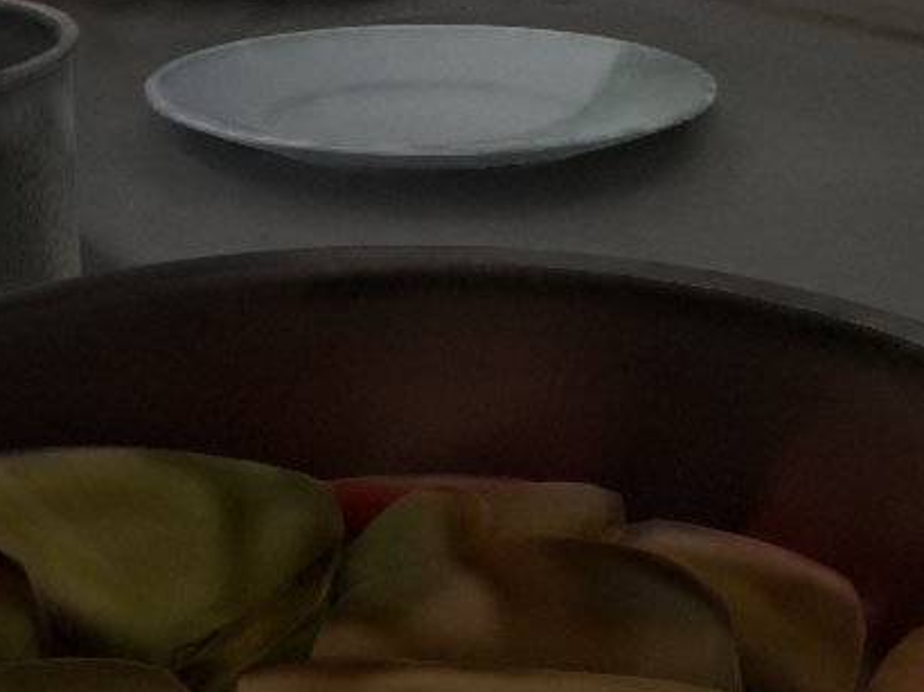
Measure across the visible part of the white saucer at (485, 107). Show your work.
Physical size ≈ 18.5 cm
Edge pixels: (146, 100), (713, 100)
Size in pixels = 713 - 146 = 567 px
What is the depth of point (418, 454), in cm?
18.7
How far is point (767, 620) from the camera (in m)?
0.144
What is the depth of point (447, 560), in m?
0.142
